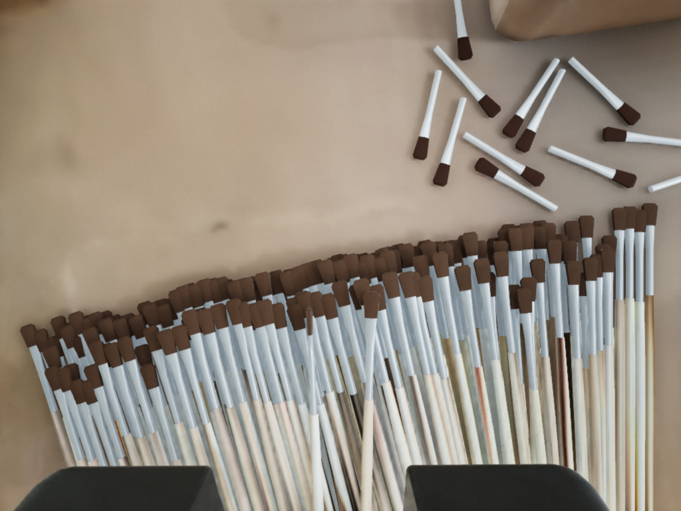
**Question:** Depth to pixel (630,137), please. I need it in inches.
**Answer:** Around 7.4 inches.

**Question:** Depth to the thin beige stick at (315,494), please. I need it in inches.
**Answer:** Around 6.3 inches.

**Question:** Depth to pixel (392,279), please. I need it in inches.
**Answer:** Around 6.4 inches.

